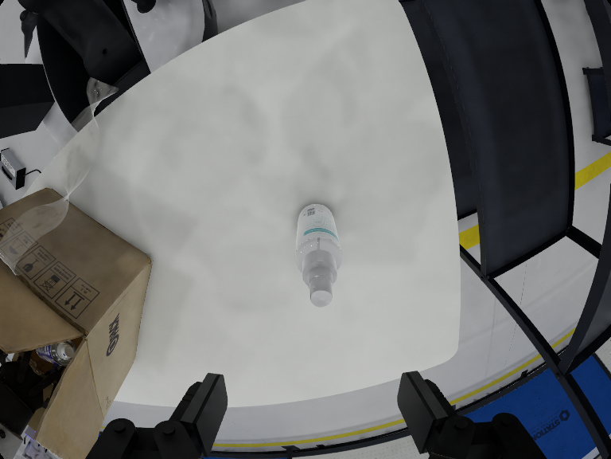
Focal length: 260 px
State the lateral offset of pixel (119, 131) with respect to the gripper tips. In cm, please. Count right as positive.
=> -23
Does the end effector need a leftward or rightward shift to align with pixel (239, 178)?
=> left
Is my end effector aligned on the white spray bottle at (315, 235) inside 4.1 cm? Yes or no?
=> no
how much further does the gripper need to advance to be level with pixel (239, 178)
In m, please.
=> 0.17
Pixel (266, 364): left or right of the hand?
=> left
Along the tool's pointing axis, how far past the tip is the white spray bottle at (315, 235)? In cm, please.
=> 10
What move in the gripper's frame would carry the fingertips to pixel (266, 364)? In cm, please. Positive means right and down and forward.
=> (-7, 17, 27)
